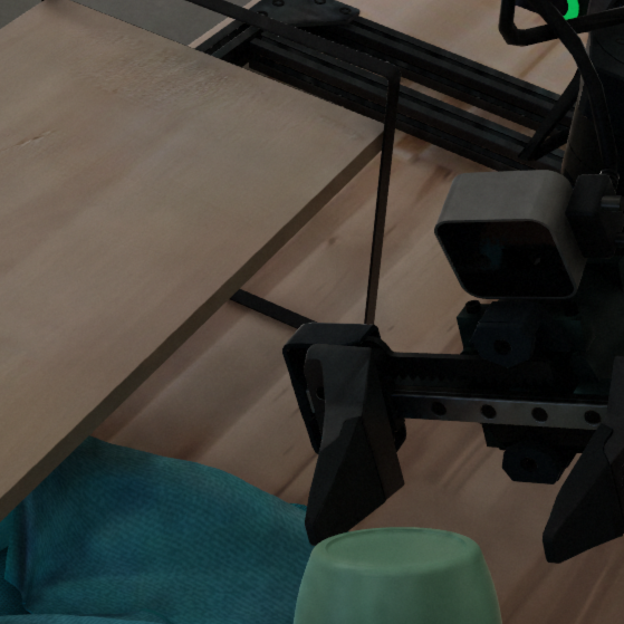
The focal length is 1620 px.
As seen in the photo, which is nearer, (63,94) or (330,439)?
(330,439)

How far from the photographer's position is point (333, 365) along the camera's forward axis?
1.910ft

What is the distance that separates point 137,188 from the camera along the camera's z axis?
0.722 m

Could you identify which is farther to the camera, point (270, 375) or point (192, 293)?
point (270, 375)

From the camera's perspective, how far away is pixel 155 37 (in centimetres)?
81.7

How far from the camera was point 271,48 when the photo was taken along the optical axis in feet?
3.463

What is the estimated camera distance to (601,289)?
59.0cm

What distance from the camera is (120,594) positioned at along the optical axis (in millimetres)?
712

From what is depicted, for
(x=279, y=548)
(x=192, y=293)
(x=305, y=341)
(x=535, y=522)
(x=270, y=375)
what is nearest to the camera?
(x=305, y=341)

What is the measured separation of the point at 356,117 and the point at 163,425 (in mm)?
183

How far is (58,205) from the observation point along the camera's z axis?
2.323 ft

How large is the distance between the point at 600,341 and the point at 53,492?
0.259m

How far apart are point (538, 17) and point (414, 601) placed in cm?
75.1

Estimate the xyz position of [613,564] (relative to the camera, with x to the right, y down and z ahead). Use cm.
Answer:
(14.5, 12.1, 76.7)

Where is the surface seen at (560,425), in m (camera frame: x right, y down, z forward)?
(0.087, 0.040, 0.565)

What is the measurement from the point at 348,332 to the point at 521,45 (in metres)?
0.123

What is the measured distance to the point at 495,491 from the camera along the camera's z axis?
2.618 ft
